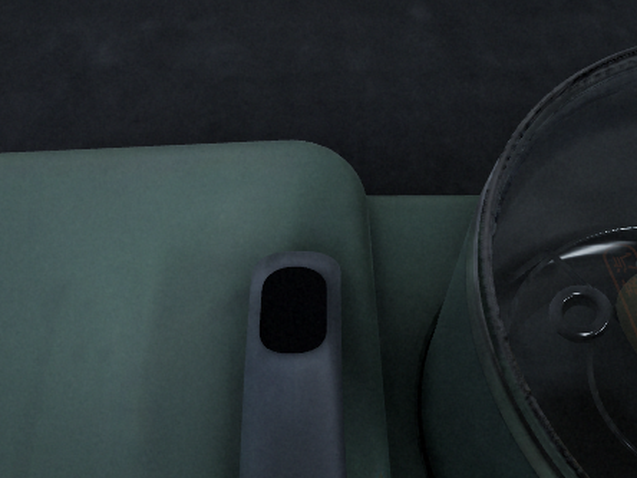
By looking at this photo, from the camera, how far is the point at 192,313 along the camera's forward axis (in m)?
0.210

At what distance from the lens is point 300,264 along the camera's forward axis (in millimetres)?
177

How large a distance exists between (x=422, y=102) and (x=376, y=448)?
0.236 m

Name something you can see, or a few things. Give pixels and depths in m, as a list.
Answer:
- green pot (459, 394): 0.183 m

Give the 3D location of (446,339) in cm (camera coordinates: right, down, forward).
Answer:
(3.4, 2.7, 19.6)

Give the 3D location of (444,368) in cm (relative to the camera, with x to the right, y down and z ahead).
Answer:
(3.4, 3.5, 19.9)

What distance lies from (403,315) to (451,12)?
0.234m

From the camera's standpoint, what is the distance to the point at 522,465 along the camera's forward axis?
15.4cm

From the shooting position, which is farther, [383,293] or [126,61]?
[126,61]

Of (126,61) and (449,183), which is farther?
(126,61)

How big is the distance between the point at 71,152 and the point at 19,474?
111 mm

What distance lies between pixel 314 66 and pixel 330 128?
0.045 meters

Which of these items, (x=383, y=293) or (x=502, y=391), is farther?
(x=383, y=293)

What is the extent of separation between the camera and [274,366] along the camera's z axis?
161 mm

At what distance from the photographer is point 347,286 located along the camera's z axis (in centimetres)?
21.4

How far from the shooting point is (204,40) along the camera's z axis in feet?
1.334

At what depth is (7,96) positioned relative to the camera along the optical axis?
38.0 centimetres

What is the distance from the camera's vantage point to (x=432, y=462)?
22.7 cm
